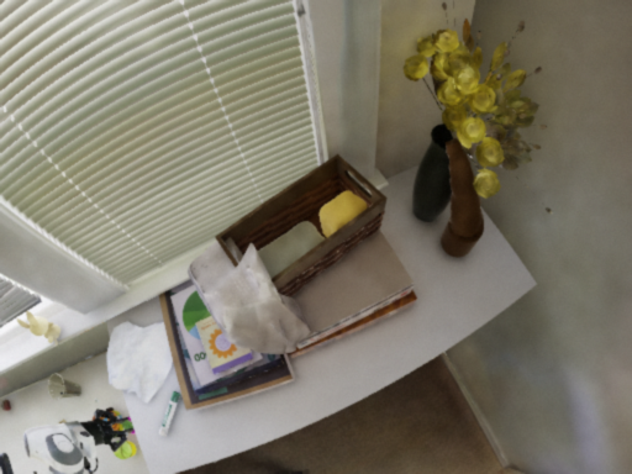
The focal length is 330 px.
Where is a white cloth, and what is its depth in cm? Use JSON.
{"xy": [269, 327], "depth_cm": 52.8}
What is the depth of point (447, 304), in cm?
71.0
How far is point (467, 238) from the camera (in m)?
0.663
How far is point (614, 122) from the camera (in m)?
0.340
